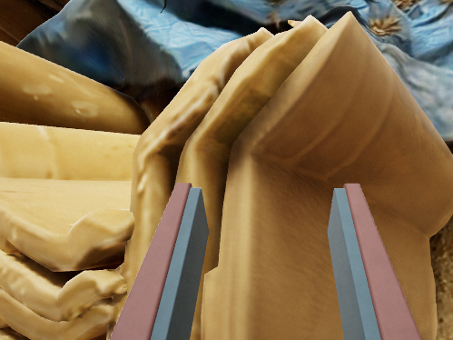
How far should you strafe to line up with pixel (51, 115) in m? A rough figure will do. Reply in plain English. It's 0.26 meters left.
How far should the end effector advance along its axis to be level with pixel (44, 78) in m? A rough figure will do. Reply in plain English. Approx. 0.31 meters.
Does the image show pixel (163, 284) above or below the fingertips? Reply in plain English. In the image, pixel (163, 284) is below the fingertips.
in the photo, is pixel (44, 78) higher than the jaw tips Yes.
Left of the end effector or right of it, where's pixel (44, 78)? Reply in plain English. From what I can see, left.
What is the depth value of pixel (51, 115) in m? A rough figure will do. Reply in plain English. About 0.41 meters.
